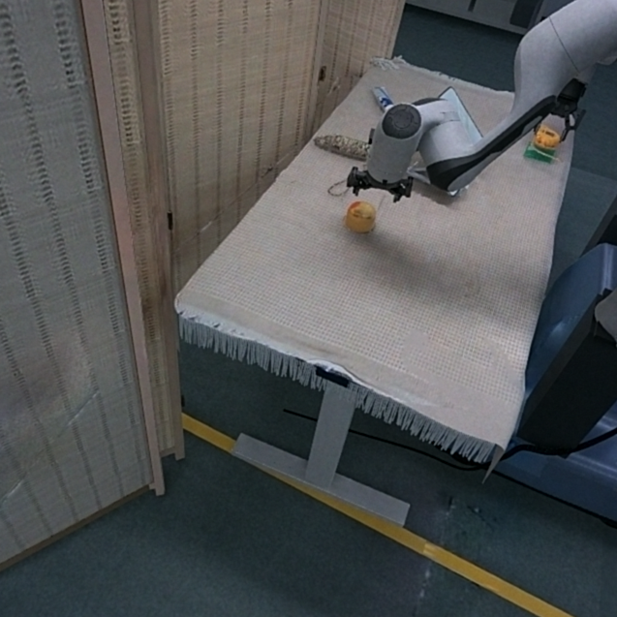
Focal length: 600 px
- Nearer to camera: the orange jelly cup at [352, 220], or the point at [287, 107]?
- The orange jelly cup at [352, 220].
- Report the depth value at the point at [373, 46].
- 2.29 m.
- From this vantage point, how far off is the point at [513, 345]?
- 1.28 m.
